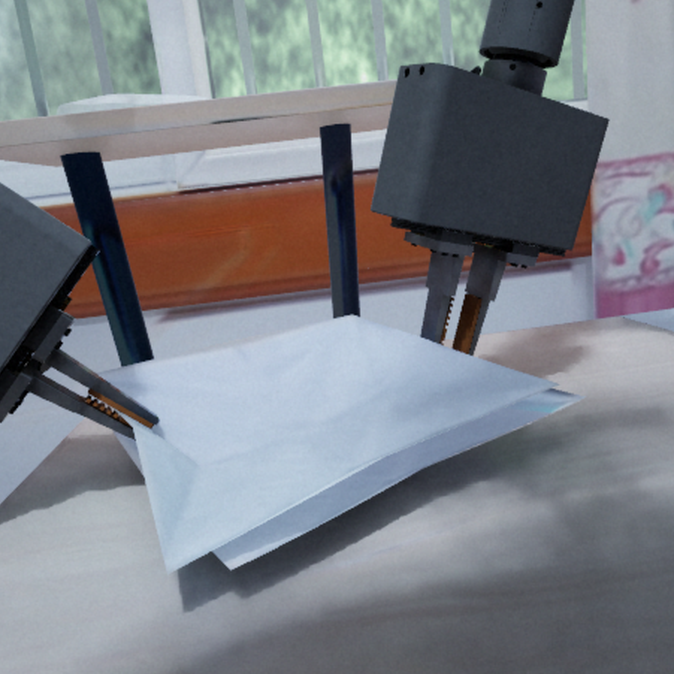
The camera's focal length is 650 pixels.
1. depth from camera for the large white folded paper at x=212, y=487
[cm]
The depth of the large white folded paper at x=212, y=487 is 31.4cm.
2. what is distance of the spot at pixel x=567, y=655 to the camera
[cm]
The spot at pixel x=567, y=655 lies at roughly 20.3cm from the camera.
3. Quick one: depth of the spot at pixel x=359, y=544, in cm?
The image puts the spot at pixel x=359, y=544 at a depth of 28.3cm.
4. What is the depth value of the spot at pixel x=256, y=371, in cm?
The spot at pixel x=256, y=371 sits 42.8cm from the camera.
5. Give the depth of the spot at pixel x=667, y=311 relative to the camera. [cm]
Along the camera's viewing axis, the spot at pixel x=667, y=311 is 62.6cm out.
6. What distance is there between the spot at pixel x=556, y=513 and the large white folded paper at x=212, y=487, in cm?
As the crow flies, the spot at pixel x=556, y=513 to the large white folded paper at x=212, y=487 is 16.0cm.
